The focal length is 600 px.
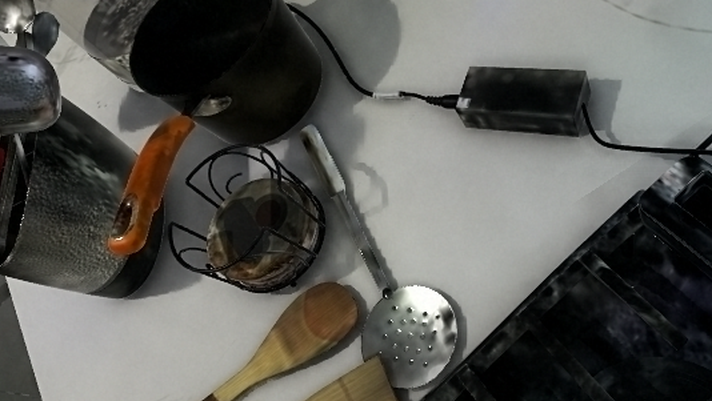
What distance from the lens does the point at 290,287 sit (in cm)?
57.1

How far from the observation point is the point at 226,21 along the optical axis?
714mm

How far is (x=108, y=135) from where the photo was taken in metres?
0.671

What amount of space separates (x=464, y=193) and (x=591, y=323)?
0.158 meters

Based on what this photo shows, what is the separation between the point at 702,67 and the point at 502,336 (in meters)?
0.283

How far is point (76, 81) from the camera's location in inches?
35.68

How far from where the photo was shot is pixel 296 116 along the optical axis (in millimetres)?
649

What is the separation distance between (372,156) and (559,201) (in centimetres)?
19.6

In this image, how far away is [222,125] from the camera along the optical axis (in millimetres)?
634

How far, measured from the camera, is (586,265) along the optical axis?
412 mm

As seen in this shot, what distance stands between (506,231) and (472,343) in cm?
9.8

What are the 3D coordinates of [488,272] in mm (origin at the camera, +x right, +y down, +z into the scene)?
(111, 60, 478)

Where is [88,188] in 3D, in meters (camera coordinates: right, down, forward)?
(-0.239, -0.009, 0.600)

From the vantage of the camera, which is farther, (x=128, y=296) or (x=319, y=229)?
(x=128, y=296)

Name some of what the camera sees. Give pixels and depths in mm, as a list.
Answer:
- pan [224, 27]: 718 mm
- steel skimmer [420, 300]: 493 mm
- steel ladle [26, 81]: 481 mm

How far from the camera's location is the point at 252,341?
563mm

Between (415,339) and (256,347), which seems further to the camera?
(256,347)
